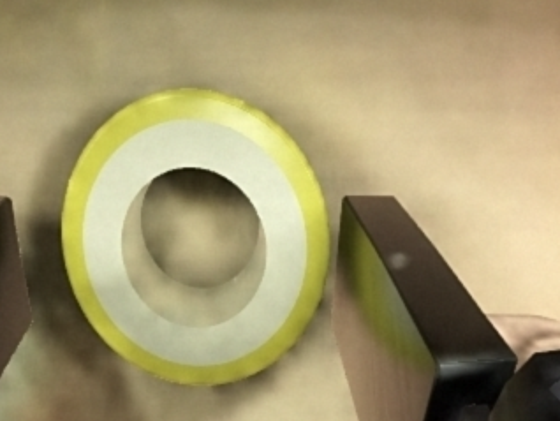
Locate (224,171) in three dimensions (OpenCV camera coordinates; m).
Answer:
(-0.007, -0.005, 0.064)

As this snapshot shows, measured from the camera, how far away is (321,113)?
8.0 centimetres

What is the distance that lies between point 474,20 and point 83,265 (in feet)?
0.235

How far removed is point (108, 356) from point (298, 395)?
34 millimetres

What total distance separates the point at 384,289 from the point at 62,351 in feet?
0.203

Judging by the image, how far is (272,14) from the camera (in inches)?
2.98

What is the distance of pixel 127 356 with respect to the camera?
6.9 cm

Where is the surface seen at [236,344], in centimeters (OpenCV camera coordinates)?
(-0.6, 1.8, 6.9)

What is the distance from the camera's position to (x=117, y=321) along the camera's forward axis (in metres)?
0.067

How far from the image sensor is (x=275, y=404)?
90 millimetres

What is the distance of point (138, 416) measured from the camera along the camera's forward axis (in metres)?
0.089

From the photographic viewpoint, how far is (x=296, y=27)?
0.076 m

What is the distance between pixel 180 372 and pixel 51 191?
0.036m

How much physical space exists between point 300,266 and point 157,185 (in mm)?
27

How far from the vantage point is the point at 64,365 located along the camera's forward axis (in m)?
0.085

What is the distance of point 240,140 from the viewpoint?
0.208 feet

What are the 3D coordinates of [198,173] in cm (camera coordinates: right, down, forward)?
(-1.3, -0.6, 8.0)
